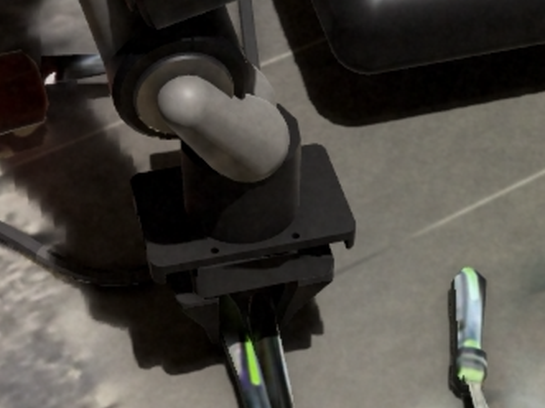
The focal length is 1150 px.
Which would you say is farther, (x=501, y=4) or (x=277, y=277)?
(x=501, y=4)

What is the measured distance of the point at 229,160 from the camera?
50.2 cm

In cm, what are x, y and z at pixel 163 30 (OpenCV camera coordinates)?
(-4.3, -6.9, 46.5)

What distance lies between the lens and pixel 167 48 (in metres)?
0.465

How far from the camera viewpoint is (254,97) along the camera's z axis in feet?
1.680

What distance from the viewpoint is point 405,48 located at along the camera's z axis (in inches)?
26.65

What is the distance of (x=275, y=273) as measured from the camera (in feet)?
1.869

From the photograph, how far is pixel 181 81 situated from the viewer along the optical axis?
18.46 inches

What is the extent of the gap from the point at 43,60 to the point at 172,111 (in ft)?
0.886

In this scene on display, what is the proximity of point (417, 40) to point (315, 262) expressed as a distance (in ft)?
0.566

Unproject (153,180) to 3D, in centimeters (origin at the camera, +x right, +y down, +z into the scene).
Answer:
(-6.0, -1.2, 58.5)

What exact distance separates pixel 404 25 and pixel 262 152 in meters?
0.190

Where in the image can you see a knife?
[465, 346]

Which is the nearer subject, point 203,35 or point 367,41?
point 203,35

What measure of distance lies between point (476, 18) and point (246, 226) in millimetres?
218

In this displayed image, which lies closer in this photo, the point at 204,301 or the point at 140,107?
the point at 140,107

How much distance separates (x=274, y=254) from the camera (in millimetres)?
565

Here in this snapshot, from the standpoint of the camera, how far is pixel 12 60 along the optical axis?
697 millimetres
